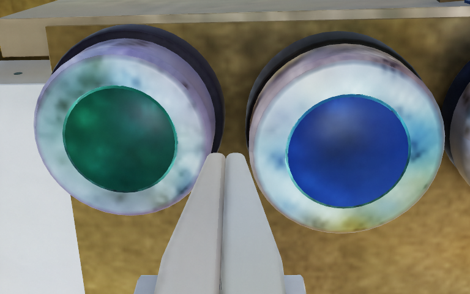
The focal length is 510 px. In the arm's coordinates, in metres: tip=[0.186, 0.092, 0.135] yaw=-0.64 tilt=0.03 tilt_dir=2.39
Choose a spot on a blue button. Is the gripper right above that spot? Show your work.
Blue button: at (369, 143)
Where the gripper would land: (235, 99)
Offset right in the image: about 0.048 m
Offset up in the image: about -0.002 m
Image right, in the arm's axes = (cos(yaw), sin(yaw)) = (cos(-0.64), sin(-0.64)) = (0.802, -0.597)
Image up, in the arm's axes = (-sin(yaw), cos(yaw)) = (0.597, 0.802)
Move = offset right * image right + offset up * image up = 0.048 * (0.802, -0.597) + (-0.002) * (0.597, 0.802) = (0.037, -0.030) m
New position = tip + move = (0.186, 0.092) + (0.037, -0.030) = (0.223, 0.062) m
Length of the move = sqrt(0.037^2 + (-0.030)^2) = 0.048 m
Lined up (within 0.02 m)? 0.048 >= 0.02, so no
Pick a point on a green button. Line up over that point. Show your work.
Green button: at (125, 138)
Where the gripper would land: (235, 99)
Offset right in the image: about -0.037 m
Offset up in the image: about -0.002 m
Image right, in the arm's axes = (cos(yaw), sin(yaw)) = (cos(-0.64), sin(-0.64)) = (0.802, -0.597)
Image up, in the arm's axes = (-sin(yaw), cos(yaw)) = (0.597, 0.802)
Move = offset right * image right + offset up * image up = -0.037 * (0.802, -0.597) + (-0.002) * (0.597, 0.802) = (-0.031, 0.020) m
New position = tip + move = (0.186, 0.092) + (-0.031, 0.020) = (0.155, 0.112) m
Length of the move = sqrt((-0.031)^2 + 0.020^2) = 0.037 m
Lined up already (within 0.02 m)? 0.037 >= 0.02, so no
